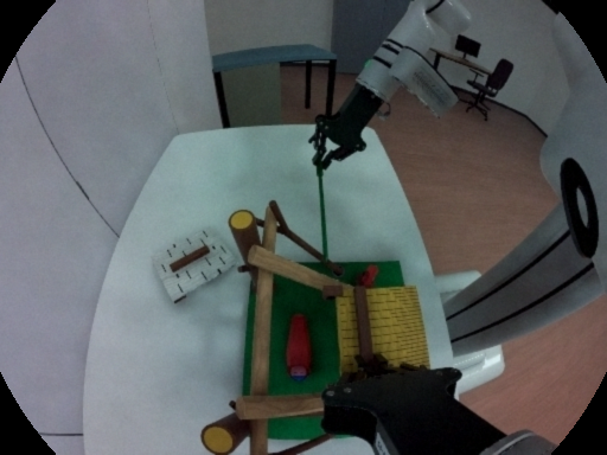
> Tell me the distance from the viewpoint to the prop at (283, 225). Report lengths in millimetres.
It's 250 mm away.
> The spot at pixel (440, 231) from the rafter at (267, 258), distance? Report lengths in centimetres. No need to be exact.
roughly 144 cm
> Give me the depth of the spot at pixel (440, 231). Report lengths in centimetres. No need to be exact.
Approximately 131 cm.
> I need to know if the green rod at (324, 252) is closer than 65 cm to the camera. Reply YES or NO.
YES.
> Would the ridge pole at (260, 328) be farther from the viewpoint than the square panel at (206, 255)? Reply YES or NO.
NO.
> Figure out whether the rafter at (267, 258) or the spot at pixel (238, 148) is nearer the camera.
The nearer one is the rafter at (267, 258).
